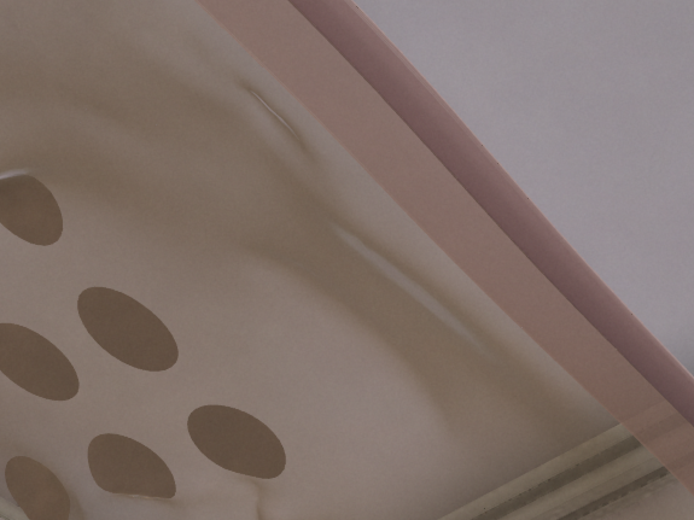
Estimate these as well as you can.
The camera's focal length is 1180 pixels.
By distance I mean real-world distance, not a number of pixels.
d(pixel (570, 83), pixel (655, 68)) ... 1.4 inches.
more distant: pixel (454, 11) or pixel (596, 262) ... Pixel (596, 262).
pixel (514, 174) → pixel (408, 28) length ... 3.5 inches.
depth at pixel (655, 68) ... 19.1 inches.
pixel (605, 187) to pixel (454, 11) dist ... 4.6 inches.
